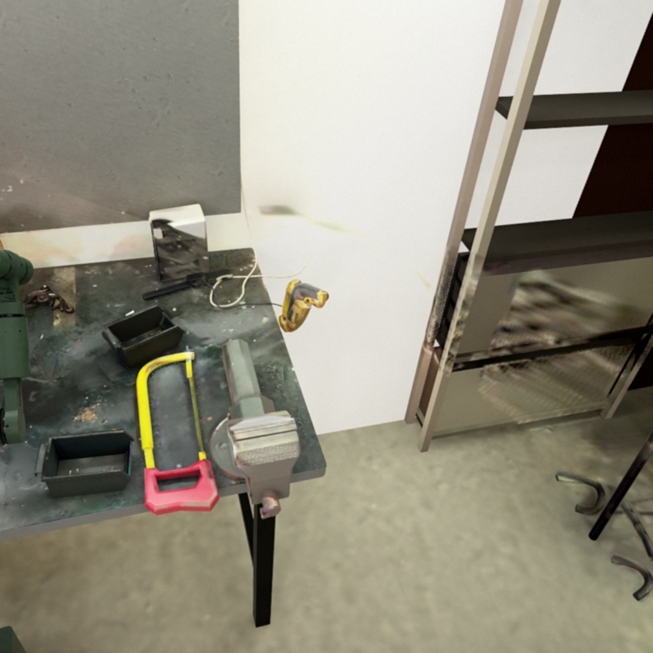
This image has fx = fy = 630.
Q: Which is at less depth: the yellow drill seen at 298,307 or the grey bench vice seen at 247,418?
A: The grey bench vice.
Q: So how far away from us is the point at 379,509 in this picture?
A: About 243 centimetres.
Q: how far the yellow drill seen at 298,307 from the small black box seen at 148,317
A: About 38 centimetres.
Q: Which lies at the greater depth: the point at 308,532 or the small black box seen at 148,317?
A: The point at 308,532.
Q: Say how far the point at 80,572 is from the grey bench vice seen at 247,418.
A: About 131 centimetres.
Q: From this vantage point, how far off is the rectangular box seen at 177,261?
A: About 173 centimetres.
